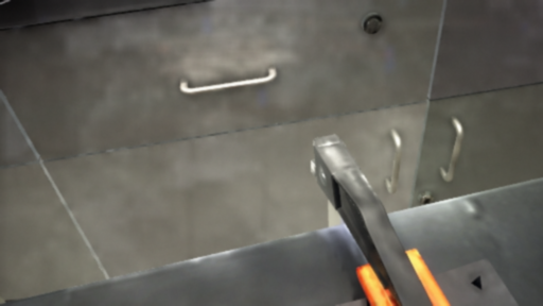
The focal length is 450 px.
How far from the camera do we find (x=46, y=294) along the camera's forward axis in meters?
0.229

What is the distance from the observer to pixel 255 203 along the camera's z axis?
25.76 inches

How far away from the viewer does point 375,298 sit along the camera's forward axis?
19.1cm

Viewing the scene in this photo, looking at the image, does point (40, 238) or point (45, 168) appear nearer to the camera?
point (45, 168)

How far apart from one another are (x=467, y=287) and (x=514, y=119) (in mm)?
497

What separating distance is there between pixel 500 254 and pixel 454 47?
0.365 meters

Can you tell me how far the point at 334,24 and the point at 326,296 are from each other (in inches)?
13.56

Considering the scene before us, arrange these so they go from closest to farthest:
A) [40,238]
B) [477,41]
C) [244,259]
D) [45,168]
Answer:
1. [244,259]
2. [477,41]
3. [45,168]
4. [40,238]

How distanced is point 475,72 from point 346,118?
6.55 inches

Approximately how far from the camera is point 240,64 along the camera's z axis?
502 millimetres

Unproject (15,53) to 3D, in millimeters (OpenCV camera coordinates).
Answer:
(-259, -100, 458)

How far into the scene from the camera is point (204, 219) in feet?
2.169

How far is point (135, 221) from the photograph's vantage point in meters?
0.643

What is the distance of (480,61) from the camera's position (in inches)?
21.48

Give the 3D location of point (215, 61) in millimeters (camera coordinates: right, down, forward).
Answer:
(-61, -100, 495)

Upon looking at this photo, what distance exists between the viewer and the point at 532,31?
1.735ft

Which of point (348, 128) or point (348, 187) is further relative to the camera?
point (348, 128)
